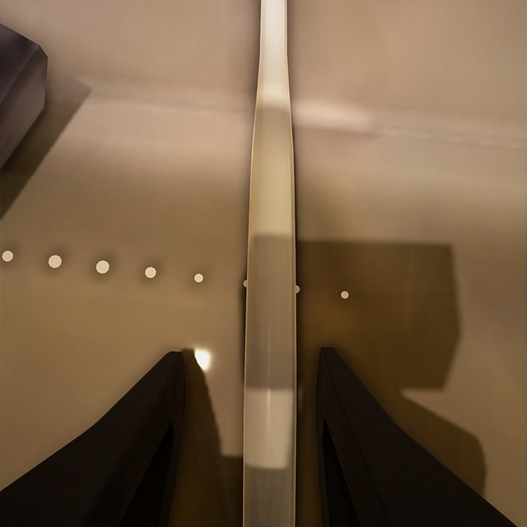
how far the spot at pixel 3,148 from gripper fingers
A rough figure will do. 7 cm
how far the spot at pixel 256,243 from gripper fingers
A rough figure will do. 3 cm
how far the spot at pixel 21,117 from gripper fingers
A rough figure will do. 8 cm
